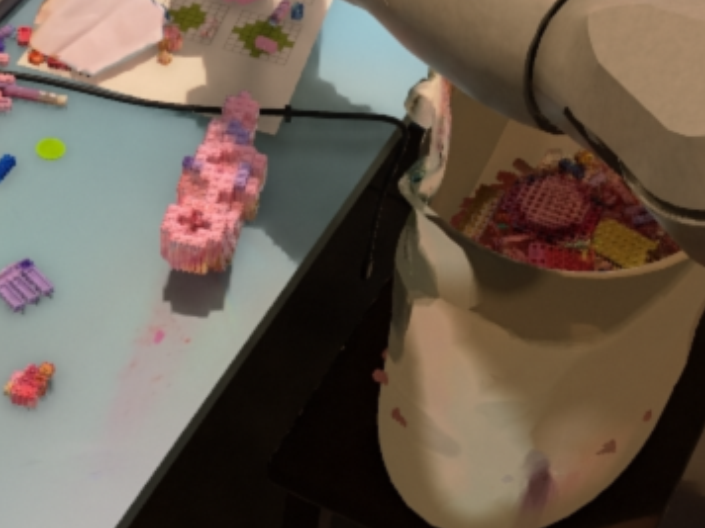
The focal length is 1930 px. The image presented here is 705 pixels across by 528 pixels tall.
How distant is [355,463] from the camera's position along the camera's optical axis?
1455mm

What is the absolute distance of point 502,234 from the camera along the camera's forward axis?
5.069 ft

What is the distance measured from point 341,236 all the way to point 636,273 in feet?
3.420

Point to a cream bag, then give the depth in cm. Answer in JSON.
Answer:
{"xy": [452, 368], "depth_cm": 131.9}

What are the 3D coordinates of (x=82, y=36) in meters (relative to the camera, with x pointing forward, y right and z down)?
(1.366, -0.190, -0.160)

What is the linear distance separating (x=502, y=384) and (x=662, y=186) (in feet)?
1.470

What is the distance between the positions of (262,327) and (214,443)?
2.771 feet

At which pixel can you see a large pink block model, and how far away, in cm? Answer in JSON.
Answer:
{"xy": [204, 224], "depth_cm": 119.9}

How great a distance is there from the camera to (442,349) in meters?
1.316

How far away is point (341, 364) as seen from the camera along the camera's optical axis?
151.6 centimetres

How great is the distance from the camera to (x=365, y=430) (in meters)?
1.476

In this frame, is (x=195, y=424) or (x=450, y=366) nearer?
(x=195, y=424)

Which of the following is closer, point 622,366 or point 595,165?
point 622,366

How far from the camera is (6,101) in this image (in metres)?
1.325

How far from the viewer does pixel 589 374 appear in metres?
1.318

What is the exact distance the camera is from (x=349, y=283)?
2235mm

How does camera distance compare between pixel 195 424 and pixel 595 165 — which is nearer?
pixel 195 424

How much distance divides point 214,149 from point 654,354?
0.343 m

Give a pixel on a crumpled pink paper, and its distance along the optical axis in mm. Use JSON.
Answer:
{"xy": [84, 22], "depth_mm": 1372}

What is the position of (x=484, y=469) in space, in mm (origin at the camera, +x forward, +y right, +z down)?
(1366, 93, 146)
